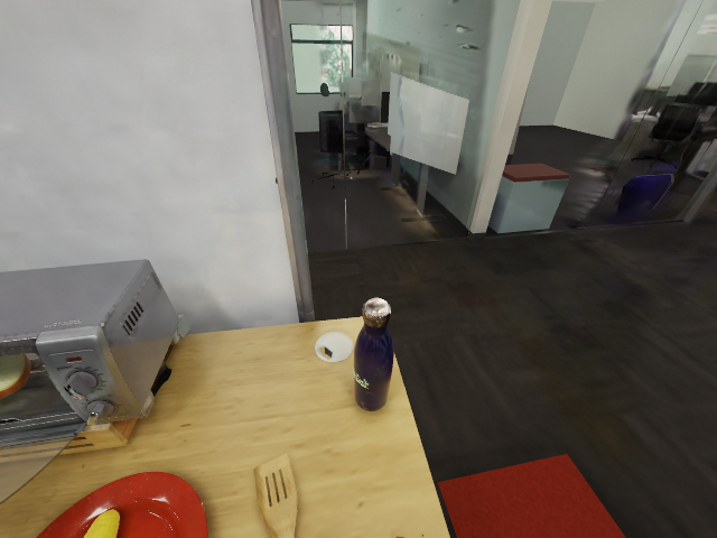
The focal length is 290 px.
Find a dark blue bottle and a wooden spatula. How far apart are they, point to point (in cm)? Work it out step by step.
Dark blue bottle: pixel (374, 378), depth: about 50.2 cm
Wooden spatula: pixel (282, 515), depth: about 43.9 cm
Offset in the image plane: about 23.2 cm
Depth offset = 50.2 - 43.9 = 6.3 cm
Straight-line distance = sqrt(offset in the image plane^2 + depth offset^2) = sqrt(23.2^2 + 6.3^2) = 24.0 cm
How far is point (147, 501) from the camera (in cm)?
44.7
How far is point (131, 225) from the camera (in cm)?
62.5
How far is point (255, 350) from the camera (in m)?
0.696
